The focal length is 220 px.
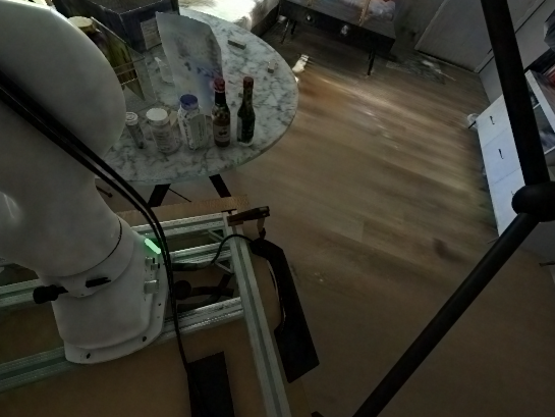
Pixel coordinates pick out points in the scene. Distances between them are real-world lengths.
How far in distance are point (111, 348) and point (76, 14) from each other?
41.71 inches

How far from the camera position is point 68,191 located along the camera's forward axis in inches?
7.65

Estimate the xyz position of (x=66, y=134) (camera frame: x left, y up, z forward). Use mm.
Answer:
(148, 51, 153)

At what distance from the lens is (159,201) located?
110.6 cm

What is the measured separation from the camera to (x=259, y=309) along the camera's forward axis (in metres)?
0.419

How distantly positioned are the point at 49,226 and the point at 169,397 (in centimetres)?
34.2

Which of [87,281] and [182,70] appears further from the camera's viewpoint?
[182,70]

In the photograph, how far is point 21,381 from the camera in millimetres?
303

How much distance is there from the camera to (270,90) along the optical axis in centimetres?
85.4

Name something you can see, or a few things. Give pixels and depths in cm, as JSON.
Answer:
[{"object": "dark sauce bottle", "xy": [245, 125], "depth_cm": 60.6}, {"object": "red capped bottle", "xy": [221, 129], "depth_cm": 59.4}, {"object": "white lidded jar", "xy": [164, 143], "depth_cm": 57.1}, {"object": "blue capped white bottle", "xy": [191, 140], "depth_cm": 58.4}]

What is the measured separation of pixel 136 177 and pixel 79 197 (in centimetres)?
36.9

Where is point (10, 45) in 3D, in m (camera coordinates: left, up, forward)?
(0.157, 0.094, 0.131)

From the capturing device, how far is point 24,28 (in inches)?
5.38

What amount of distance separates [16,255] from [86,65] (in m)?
0.200

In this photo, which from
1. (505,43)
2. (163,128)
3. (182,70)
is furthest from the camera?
(182,70)

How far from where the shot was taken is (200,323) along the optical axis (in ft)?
1.269

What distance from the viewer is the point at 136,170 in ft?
1.807

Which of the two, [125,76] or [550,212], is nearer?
[550,212]
